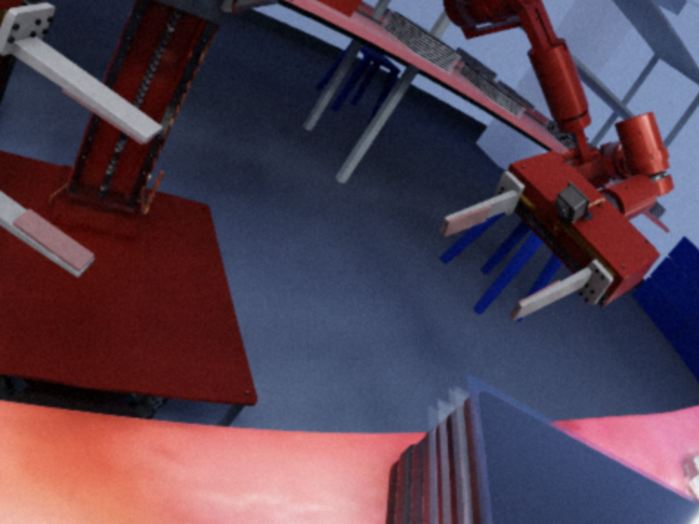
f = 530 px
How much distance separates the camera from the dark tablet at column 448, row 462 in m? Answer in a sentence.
From the viewpoint of this photo, the dark tablet at column 448, row 462 is 0.19 m away.

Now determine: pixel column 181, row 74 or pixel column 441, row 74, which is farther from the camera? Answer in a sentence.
Of the two, pixel column 181, row 74 and pixel column 441, row 74, the farther is pixel column 441, row 74.

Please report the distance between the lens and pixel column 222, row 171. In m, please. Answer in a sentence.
Looking through the camera, pixel column 222, row 171 is about 1.99 m away.

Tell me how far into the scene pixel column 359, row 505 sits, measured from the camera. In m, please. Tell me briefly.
Pixel column 359, row 505 sits 0.21 m from the camera.

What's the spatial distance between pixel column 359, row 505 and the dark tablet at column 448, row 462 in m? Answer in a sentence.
The real-world distance between pixel column 359, row 505 and the dark tablet at column 448, row 462 is approximately 0.05 m.

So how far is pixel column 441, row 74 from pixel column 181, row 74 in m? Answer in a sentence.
Pixel column 441, row 74 and pixel column 181, row 74 are 1.21 m apart.

